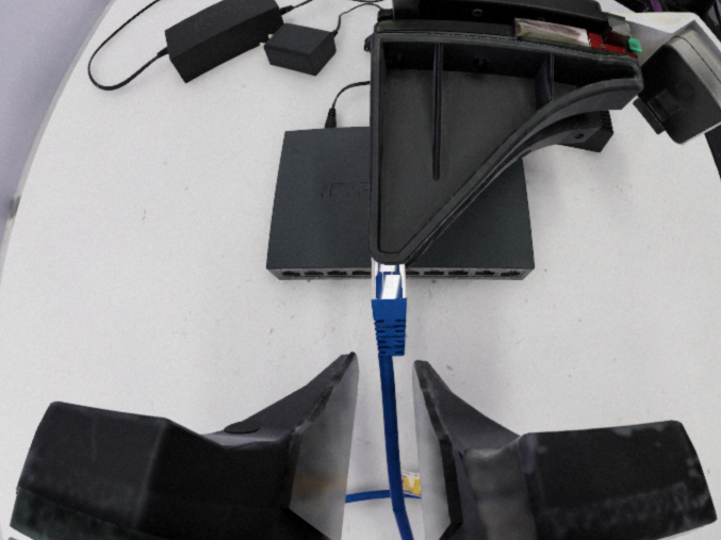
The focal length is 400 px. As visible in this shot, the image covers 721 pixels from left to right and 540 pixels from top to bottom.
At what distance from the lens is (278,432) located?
74 mm

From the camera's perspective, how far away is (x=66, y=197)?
312 mm

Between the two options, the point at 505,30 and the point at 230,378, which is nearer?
the point at 505,30

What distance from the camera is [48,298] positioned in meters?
0.283

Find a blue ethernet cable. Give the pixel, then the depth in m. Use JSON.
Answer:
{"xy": [392, 426], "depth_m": 0.139}

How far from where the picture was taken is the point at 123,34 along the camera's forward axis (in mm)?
383

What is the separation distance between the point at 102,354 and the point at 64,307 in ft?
0.220

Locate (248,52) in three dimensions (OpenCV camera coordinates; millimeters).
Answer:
(-110, -205, 330)

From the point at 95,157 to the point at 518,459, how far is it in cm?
41.9

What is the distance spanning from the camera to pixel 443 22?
0.117m

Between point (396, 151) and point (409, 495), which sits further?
point (409, 495)

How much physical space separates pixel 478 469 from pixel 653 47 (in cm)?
17.5

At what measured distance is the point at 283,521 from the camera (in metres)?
0.064

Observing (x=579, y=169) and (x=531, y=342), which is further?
(x=579, y=169)

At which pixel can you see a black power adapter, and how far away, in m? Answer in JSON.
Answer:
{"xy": [199, 36], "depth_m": 0.297}

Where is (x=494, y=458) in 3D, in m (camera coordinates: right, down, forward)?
(0.015, 0.022, 0.040)

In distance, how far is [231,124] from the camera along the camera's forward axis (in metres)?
0.304

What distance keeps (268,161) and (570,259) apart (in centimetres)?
22.6

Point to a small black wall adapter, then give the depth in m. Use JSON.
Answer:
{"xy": [309, 43], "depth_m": 0.288}

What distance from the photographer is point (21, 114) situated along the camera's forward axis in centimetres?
34.7
